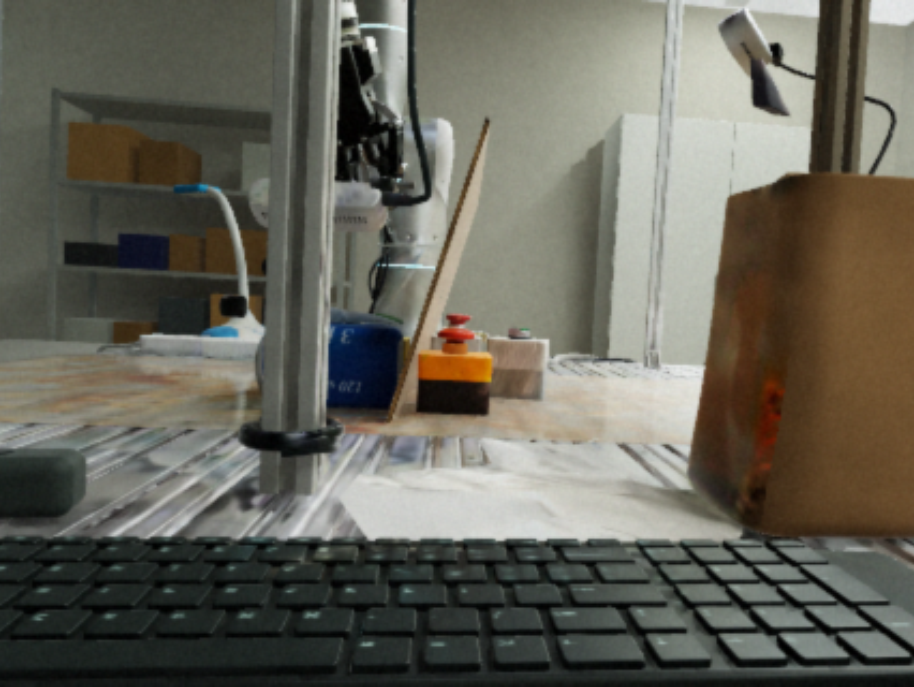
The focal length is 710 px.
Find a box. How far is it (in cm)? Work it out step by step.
Pixel: (513, 359)
Endpoints: (518, 329), (518, 398)
Span in pixels = 398 - 329 = 69 px
True span ≈ 8.7 cm
Distance from the camera = focal length · true span / span in pixels = 710 · 8.7 / 69 = 89.5 cm
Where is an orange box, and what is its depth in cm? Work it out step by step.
Pixel: (462, 370)
Endpoints: (452, 413), (456, 326)
Span in pixels = √((456 - 452)² + (413 - 326)²) = 87 px
True span ≈ 9.1 cm
Distance from the camera = focal length · true span / span in pixels = 710 · 9.1 / 87 = 74.3 cm
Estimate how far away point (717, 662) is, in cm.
20.2
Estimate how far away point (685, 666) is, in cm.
19.7
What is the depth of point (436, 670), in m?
0.19
